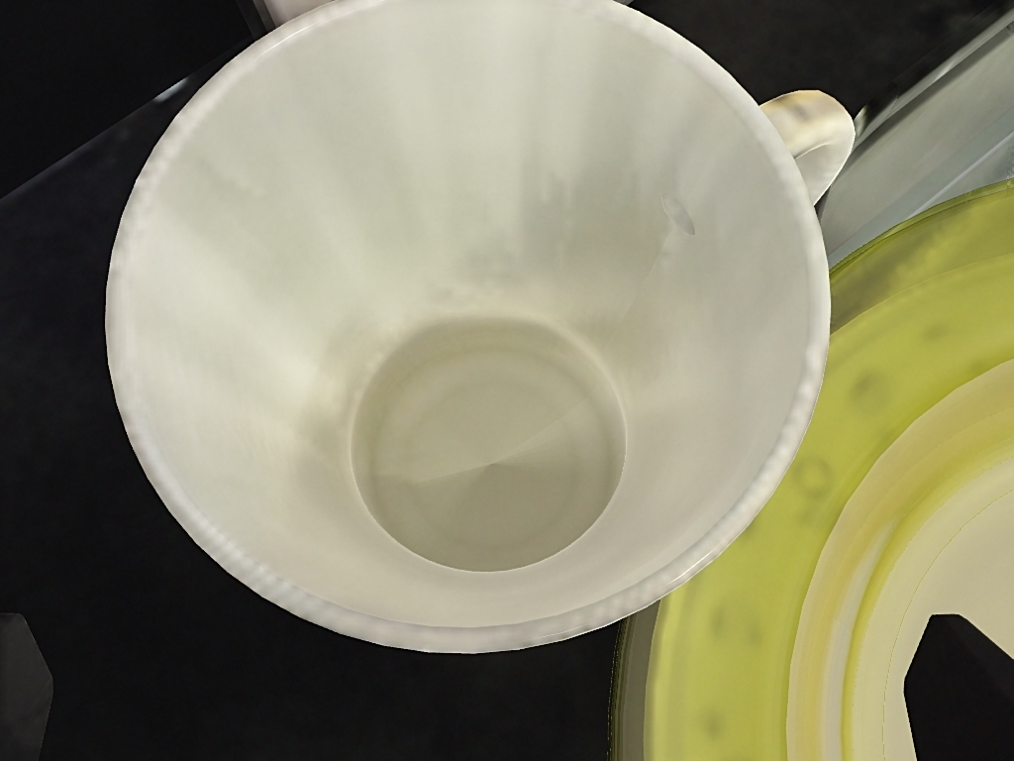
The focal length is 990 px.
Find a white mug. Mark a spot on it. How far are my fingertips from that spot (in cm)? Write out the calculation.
Where the fingertips would meet: pixel (477, 647), depth ≈ 11.2 cm
White mug: pixel (416, 434), depth ≈ 24.0 cm
Forward = object depth - fingertip depth = 24.0 - 11.2 = 12.8 cm
Right of the fingertips ≈ -1.9 cm
Down from the fingertips ≈ -1.7 cm
Total distance = sqrt(forward^2 + right^2 + down^2) = sqrt(12.8^2 + (-1.9)^2 + (-1.7)^2) = 13.1 cm
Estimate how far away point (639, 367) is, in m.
0.195
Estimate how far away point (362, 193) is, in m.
0.173
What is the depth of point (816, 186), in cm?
18.1
